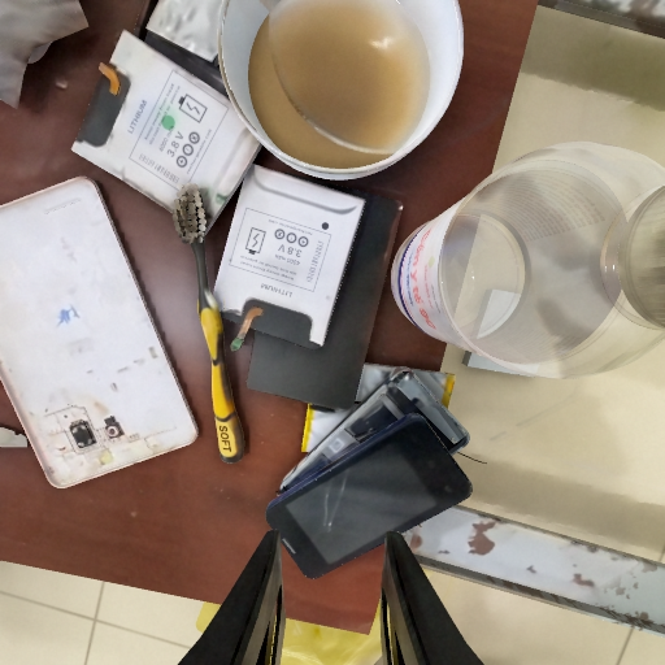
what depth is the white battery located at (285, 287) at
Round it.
Close to 8 in.

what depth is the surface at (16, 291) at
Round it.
Close to 8 in.

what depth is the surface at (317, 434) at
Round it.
Close to 9 in.

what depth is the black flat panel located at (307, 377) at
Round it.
Close to 9 in.

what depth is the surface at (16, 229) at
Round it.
Close to 8 in.

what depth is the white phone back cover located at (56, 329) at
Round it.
Close to 9 in.

